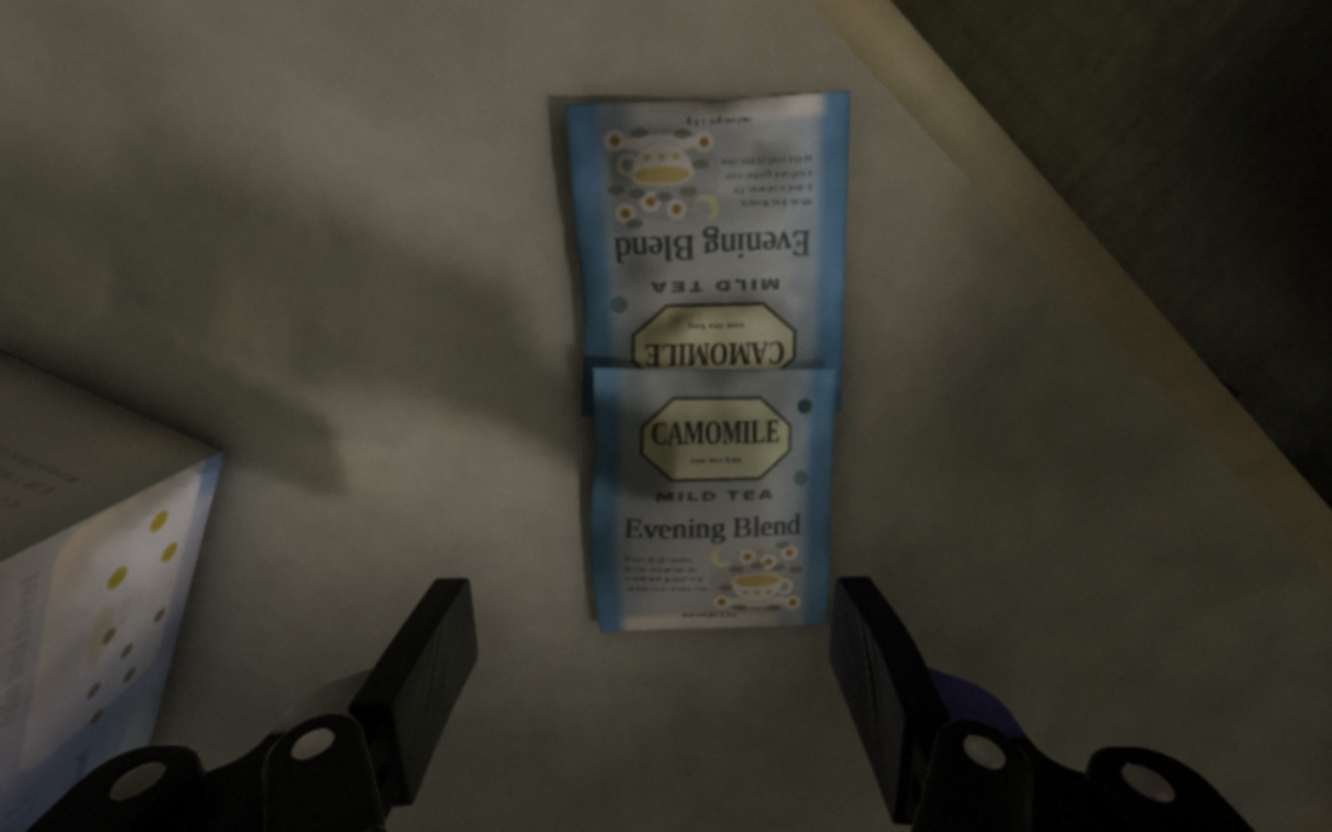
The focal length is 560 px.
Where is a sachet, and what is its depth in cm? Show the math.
Location: (757, 479)
Endpoints: (591, 500), (830, 500)
Size in the image = 830 - 591 = 239 px
Actual size ≈ 6.7 cm
Distance from the camera = focal length · actual size / size in the image = 560 · 6.7 / 239 = 15.7 cm
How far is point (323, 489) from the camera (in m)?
0.157
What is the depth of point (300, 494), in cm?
15.8
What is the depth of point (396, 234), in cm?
13.9
